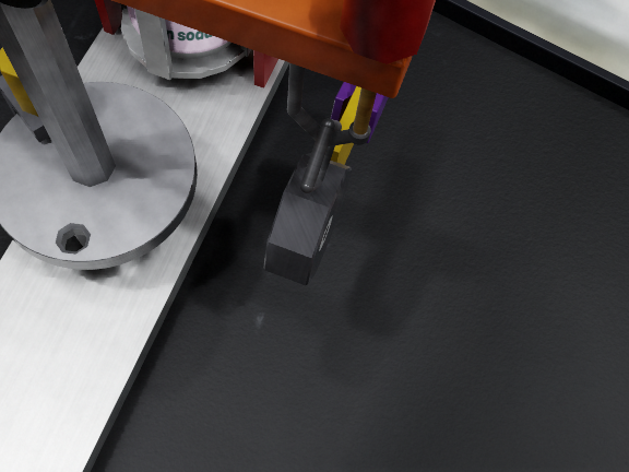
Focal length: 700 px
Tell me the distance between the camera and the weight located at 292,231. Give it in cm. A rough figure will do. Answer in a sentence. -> The range from the camera to the weight located at 292,231 is 19 centimetres.
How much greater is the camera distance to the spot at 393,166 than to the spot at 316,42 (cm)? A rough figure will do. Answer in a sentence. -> The camera's distance to the spot at 393,166 is greater than its distance to the spot at 316,42 by 18 centimetres.
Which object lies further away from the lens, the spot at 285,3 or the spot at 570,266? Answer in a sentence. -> Measured from the camera, the farther of the spot at 285,3 and the spot at 570,266 is the spot at 570,266.
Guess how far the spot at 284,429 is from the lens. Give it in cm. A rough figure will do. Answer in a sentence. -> From where the picture was taken, the spot at 284,429 is about 27 centimetres away.
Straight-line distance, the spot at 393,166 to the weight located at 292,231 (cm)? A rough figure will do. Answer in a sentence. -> The straight-line distance between the spot at 393,166 and the weight located at 292,231 is 14 centimetres.
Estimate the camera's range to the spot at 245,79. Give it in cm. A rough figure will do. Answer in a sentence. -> The camera is separated from the spot at 245,79 by 32 centimetres.
